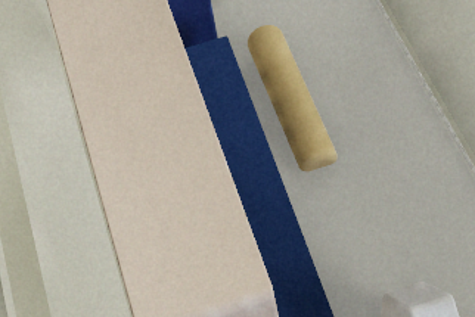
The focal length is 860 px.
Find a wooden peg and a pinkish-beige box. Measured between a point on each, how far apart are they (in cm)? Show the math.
Wooden peg: at (279, 67), depth ≈ 39.6 cm
Pinkish-beige box: at (188, 274), depth ≈ 27.6 cm
Offset across the image ≈ 9.3 cm
Depth offset = 39.6 − 27.6 = 12.0 cm
Straight-line distance = √(offset across the image² + depth offset²) = √(9.3² + 12.0²) = 15.2 cm
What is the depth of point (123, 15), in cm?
33.0
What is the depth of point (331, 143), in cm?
38.0
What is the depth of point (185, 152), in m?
0.298
